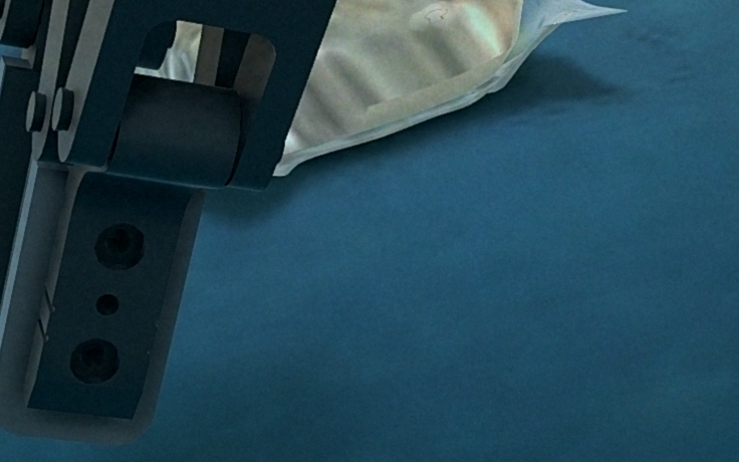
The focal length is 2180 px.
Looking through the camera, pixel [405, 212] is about 422 mm away.
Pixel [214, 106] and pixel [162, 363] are 49 mm apart.
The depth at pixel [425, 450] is 337 mm.
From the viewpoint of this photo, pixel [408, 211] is 422 mm away.
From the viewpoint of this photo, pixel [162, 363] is 290 mm away.
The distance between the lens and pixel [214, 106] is 254 mm.
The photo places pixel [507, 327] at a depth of 371 mm.
